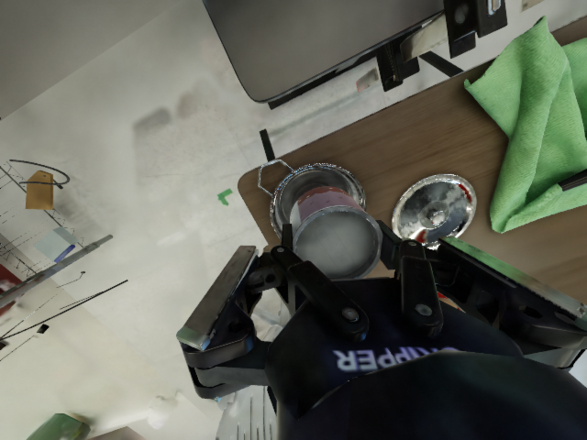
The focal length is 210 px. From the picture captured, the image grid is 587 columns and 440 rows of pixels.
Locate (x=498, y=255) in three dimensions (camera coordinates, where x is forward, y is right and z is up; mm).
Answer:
(277, 275, -47)

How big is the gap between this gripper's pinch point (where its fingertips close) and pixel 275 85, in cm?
12.9

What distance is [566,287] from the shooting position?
302 millimetres

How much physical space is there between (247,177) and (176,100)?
2.733 feet

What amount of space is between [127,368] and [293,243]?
198.0cm

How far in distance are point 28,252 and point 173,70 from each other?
1.203 m

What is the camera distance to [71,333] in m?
1.282

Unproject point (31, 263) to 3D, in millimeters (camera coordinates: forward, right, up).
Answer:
(1089, -1379, -229)

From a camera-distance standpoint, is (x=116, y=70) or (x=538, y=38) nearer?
(x=538, y=38)

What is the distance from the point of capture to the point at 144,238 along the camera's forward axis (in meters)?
1.043

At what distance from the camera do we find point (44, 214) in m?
0.988

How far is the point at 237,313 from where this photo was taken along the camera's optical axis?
0.255ft

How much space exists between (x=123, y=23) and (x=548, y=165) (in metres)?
1.186

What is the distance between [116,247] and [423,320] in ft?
4.519

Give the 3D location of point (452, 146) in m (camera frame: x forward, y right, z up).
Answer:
(0.221, 0.170, 0.079)

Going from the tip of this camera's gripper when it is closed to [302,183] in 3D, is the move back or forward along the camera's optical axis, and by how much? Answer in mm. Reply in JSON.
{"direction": "forward", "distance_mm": 60}

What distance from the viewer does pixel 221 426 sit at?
0.553 metres

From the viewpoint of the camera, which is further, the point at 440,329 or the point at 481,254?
the point at 481,254

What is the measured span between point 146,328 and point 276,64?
1633 millimetres

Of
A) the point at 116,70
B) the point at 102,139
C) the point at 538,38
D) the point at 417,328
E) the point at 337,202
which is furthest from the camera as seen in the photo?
the point at 102,139

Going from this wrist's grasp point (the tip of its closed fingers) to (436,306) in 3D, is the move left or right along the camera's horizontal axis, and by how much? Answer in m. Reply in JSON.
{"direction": "right", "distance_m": 0.020}

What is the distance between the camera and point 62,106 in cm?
81.8

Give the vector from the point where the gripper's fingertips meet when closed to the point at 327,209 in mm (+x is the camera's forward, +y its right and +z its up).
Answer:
(-38, -8, 15)

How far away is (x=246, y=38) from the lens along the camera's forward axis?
161 mm

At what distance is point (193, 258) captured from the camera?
1090 millimetres

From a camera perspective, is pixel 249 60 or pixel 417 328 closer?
pixel 417 328

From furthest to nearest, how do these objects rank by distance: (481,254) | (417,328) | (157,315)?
(157,315)
(481,254)
(417,328)
